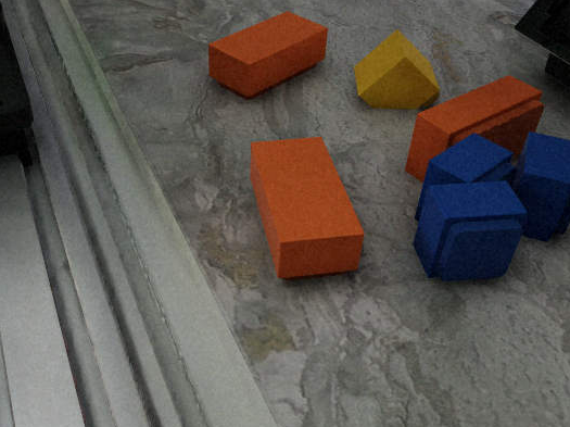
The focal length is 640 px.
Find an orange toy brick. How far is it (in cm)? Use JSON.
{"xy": [308, 213], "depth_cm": 24.2}
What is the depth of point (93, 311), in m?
0.238
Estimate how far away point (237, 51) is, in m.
0.339
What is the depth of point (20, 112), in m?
0.293
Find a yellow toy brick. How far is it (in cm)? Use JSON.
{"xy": [383, 87], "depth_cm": 33.6}
